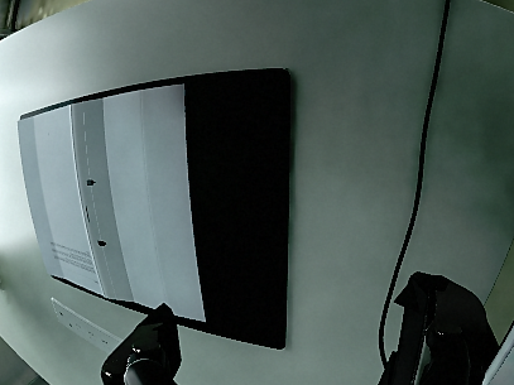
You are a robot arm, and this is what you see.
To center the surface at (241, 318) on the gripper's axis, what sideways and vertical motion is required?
50 mm left and 103 mm down

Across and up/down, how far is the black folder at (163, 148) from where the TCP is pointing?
130 mm left and 104 mm up

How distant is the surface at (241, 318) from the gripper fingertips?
About 246 mm

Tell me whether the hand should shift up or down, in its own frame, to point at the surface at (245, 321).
Down

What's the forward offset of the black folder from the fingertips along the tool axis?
About 187 mm

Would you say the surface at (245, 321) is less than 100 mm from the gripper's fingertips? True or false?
False

